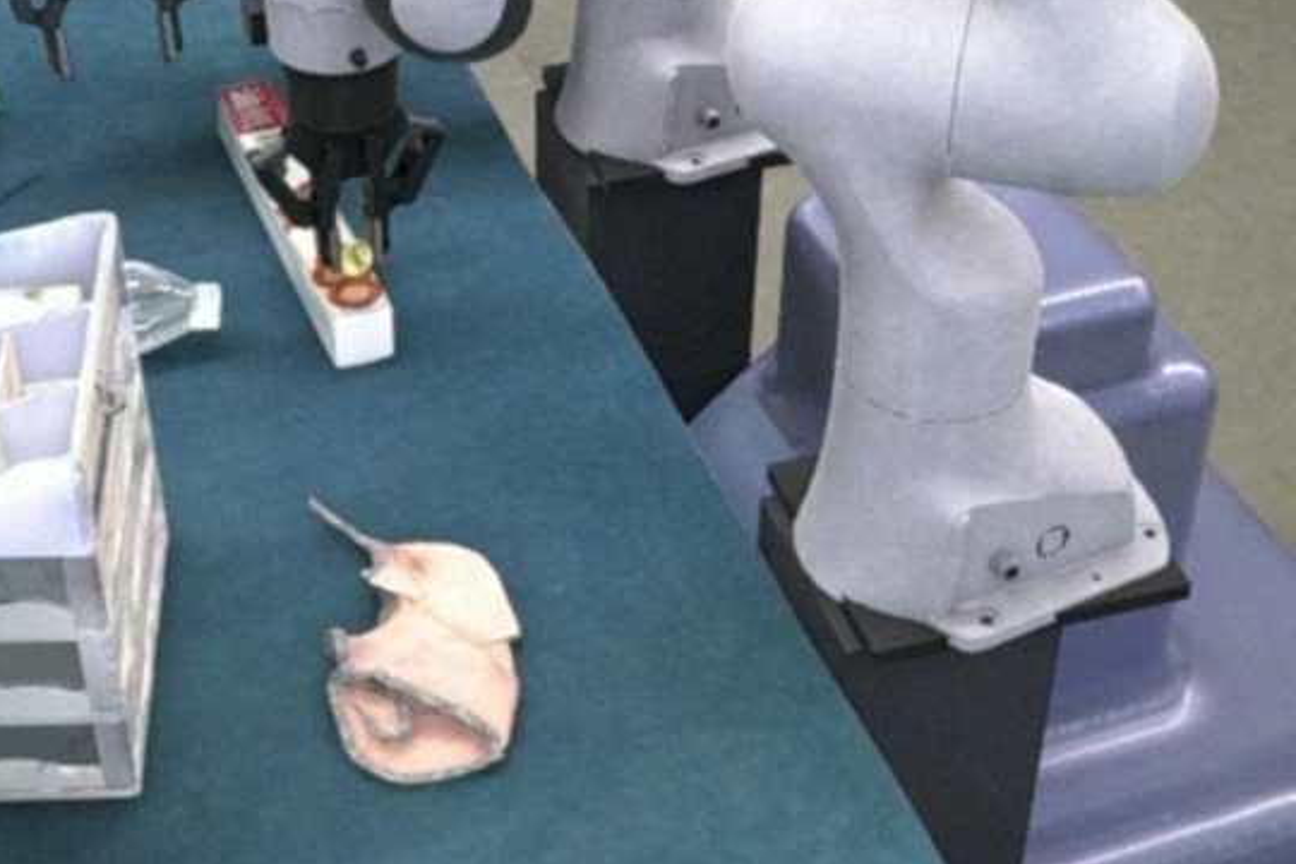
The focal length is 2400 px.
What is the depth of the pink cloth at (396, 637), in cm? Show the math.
Physical size ~ 11.4 cm
Opposite edges: (324, 645), (518, 625)
Size in pixels = sqrt((518 - 324)**2 + (645 - 625)**2) = 195 px
Depth = focal length * physical size / size in pixels = 2400 * 11.4 / 195 = 140.3 cm
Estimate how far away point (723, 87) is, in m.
1.788
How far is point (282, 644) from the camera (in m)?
1.391
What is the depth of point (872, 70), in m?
1.234
